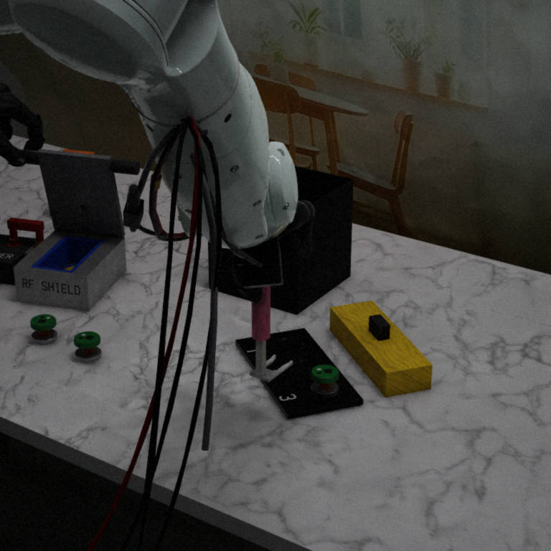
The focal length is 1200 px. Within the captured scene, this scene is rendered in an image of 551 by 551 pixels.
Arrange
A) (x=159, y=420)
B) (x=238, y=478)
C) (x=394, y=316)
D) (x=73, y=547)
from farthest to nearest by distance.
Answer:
(x=73, y=547), (x=394, y=316), (x=159, y=420), (x=238, y=478)

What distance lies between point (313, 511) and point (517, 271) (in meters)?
0.633

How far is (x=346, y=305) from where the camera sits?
1520 millimetres

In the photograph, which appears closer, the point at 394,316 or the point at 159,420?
the point at 159,420

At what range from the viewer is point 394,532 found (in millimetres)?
1158

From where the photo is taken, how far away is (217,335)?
151.8 centimetres

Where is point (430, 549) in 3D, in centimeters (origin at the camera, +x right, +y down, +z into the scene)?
(14.7, 25.8, 113.6)

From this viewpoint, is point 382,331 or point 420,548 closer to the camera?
point 420,548

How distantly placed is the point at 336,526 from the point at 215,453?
0.176 metres

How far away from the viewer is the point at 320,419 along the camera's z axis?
1341mm

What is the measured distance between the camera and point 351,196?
1.618 metres

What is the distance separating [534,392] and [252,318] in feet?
1.163

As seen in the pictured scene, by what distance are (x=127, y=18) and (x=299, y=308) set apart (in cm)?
88.1

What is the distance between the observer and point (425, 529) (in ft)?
3.817

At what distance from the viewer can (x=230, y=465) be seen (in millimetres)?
1260

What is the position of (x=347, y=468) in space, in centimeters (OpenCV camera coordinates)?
(7.5, 20.2, 125.4)

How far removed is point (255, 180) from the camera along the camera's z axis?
93.5cm
